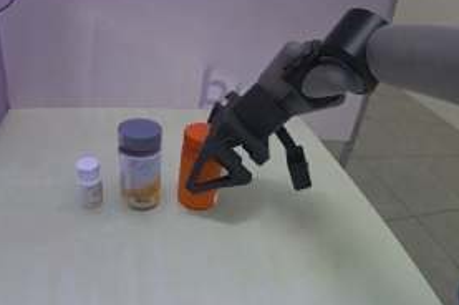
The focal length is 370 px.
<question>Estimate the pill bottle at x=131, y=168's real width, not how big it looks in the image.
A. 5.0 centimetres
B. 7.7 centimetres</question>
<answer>A</answer>
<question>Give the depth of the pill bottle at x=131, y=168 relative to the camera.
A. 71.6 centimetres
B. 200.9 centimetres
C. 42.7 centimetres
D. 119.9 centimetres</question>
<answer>C</answer>
